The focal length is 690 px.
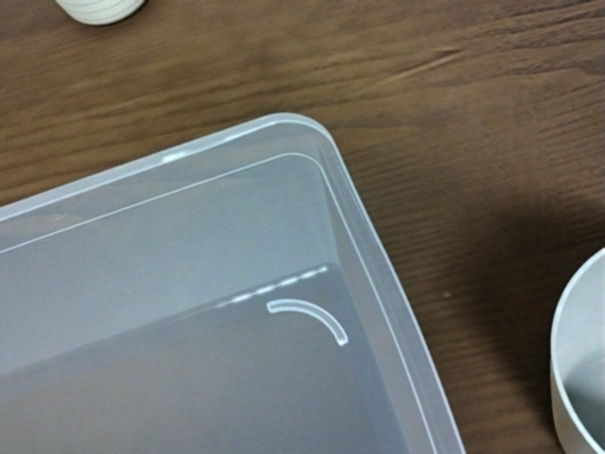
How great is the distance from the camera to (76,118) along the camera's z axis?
0.373m

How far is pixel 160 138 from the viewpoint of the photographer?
1.165 ft

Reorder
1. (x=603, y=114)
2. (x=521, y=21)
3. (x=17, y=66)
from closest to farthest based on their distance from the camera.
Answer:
(x=603, y=114), (x=521, y=21), (x=17, y=66)

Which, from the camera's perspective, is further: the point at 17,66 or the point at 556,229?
the point at 17,66

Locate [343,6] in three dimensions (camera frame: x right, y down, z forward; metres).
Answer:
(0.022, -0.119, 0.371)

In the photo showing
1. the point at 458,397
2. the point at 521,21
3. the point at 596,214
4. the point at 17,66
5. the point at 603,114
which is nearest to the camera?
the point at 458,397

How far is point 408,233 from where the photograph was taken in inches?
11.92

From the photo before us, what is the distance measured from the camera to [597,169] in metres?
0.298

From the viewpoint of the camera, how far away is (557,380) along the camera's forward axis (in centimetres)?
18.0

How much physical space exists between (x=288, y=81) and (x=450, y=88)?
82mm

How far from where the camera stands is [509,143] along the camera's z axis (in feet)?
1.026

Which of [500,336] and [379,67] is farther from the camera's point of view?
[379,67]

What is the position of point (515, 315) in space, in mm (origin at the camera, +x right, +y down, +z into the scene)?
(86, 36, 277)

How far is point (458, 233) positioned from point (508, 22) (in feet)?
0.394

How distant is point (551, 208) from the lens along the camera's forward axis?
29.5cm

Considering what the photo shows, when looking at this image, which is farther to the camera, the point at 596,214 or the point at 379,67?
the point at 379,67

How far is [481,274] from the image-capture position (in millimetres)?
288

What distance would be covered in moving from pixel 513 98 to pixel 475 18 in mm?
54

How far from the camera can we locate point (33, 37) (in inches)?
16.12

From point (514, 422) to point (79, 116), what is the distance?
26.7 cm

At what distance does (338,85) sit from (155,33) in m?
0.117

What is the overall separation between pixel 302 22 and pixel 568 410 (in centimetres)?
26.1

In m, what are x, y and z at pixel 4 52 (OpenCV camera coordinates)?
(-0.178, -0.104, 0.409)
